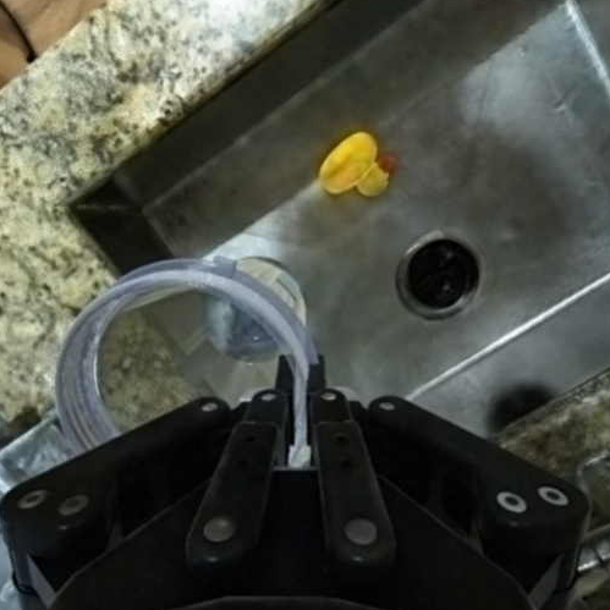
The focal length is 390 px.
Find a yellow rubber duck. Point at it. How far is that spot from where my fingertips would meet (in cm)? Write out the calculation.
Where the fingertips would meet: at (301, 375), depth ~ 17.3 cm
Yellow rubber duck: at (353, 161), depth ~ 39.7 cm
Ahead = object depth - fingertip depth = 39.7 - 17.3 = 22.4 cm
Right of the fingertips ~ 4.8 cm
Down from the fingertips ~ -17.2 cm
Distance = sqrt(ahead**2 + right**2 + down**2) = sqrt(22.4**2 + 4.8**2 + (-17.2)**2) = 28.6 cm
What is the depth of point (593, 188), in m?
0.455
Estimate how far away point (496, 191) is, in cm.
46.0
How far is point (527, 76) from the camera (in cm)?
43.1
